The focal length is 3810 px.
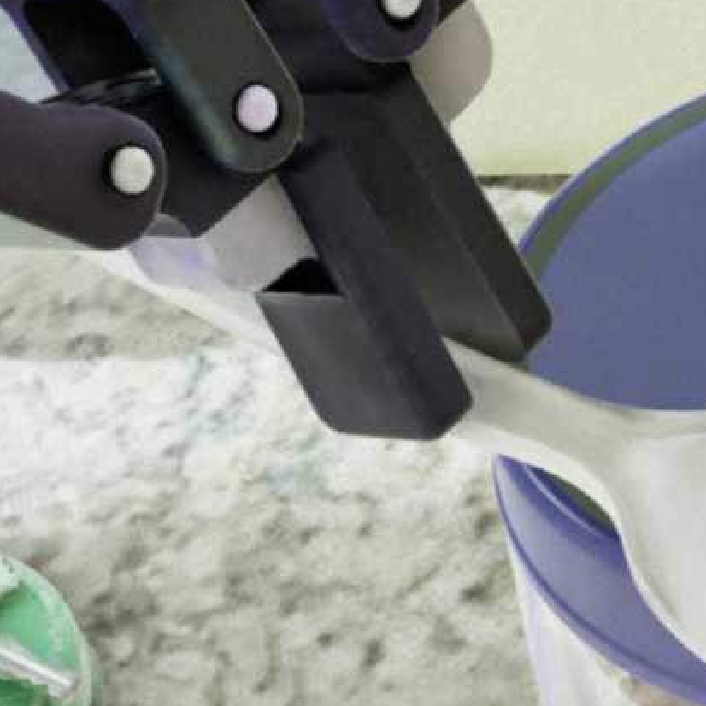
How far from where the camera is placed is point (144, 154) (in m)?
0.39

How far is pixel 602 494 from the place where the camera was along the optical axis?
1.353ft

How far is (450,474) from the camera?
766 mm

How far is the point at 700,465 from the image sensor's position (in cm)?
40.4

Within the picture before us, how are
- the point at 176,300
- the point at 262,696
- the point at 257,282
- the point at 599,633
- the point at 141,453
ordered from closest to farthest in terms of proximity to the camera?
the point at 257,282 < the point at 176,300 < the point at 599,633 < the point at 262,696 < the point at 141,453

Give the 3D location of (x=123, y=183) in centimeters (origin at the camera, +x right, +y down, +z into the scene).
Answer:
(-2.3, -1.7, 39.0)

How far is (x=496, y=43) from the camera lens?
2.634 ft

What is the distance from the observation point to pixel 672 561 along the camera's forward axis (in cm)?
40.1

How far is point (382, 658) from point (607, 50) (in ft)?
0.48

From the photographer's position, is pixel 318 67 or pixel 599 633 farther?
pixel 599 633

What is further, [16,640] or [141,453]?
[141,453]

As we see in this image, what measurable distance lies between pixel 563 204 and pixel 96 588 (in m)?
0.24

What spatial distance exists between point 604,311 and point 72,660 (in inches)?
8.76

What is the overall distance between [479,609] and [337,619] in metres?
0.03

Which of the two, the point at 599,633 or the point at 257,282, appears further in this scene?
the point at 599,633

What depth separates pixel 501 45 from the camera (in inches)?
31.61

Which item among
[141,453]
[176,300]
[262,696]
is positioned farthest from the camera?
[141,453]

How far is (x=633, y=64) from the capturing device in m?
0.80

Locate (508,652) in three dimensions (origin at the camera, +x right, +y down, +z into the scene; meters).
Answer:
(0.030, 0.057, 0.728)

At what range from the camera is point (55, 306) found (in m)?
0.83

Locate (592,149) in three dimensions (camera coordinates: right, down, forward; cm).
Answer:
(5.1, -4.4, 81.9)

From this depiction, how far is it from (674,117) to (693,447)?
160 millimetres

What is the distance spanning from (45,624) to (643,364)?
0.24 metres
